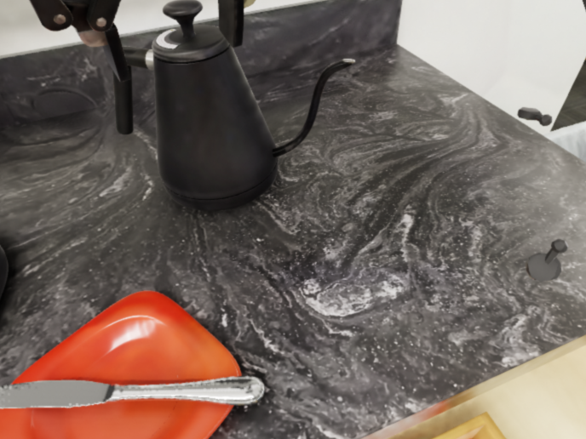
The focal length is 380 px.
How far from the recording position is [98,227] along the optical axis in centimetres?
43.4

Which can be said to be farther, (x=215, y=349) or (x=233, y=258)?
(x=233, y=258)

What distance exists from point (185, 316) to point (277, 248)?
0.117 meters

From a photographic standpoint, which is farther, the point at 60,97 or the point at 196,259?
the point at 60,97

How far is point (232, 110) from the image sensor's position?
386 millimetres

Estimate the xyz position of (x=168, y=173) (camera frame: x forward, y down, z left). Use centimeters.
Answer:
(42.5, -5.1, 13.9)

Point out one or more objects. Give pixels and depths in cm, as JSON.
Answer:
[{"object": "black kettle", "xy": [197, 145], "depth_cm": 39.0}, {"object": "kettle lid", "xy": [198, 38], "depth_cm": 36.3}, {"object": "silver knife", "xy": [88, 396], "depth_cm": 28.1}]

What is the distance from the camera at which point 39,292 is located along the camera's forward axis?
0.374 m

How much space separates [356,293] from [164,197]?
261 millimetres

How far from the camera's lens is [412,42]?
787 millimetres

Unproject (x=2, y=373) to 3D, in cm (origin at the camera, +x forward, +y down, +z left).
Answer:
(31.7, 12.8, 24.1)

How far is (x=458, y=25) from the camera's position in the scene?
79.9cm

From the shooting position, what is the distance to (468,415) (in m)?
0.411

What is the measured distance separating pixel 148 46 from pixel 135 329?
18.50 inches

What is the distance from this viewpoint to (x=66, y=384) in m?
0.290

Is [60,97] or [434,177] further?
[60,97]

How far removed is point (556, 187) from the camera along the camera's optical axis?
0.438 m

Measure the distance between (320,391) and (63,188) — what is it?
410 mm
